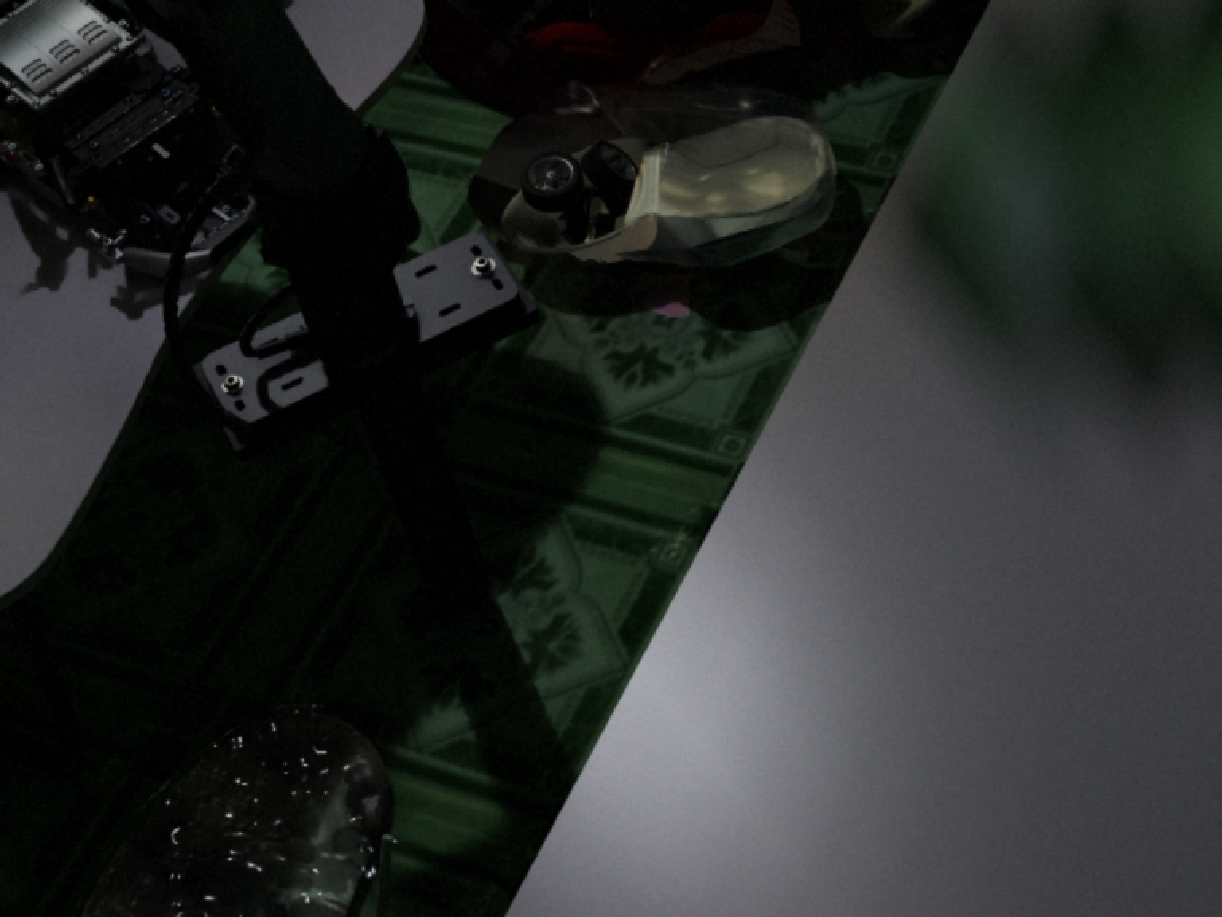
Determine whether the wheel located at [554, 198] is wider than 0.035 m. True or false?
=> True.
